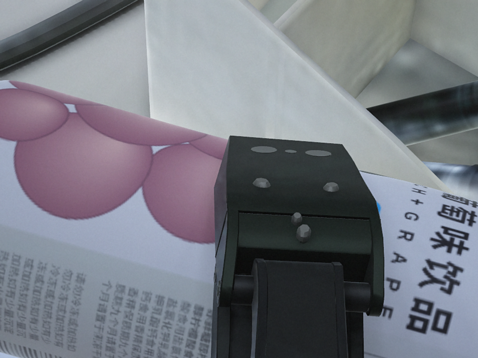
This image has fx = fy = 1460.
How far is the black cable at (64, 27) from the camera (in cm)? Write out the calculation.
Actual span: about 1.1 cm
Edges: (57, 13), (69, 37)
Span in the image = sqrt((69 - 57)^2 + (37 - 13)^2) = 27 px
Depth = focal length * actual span / span in the image = 1460 * 1.1 / 27 = 59.5 cm
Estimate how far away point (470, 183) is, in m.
0.504
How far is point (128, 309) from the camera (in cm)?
32.5
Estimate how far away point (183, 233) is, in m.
0.324
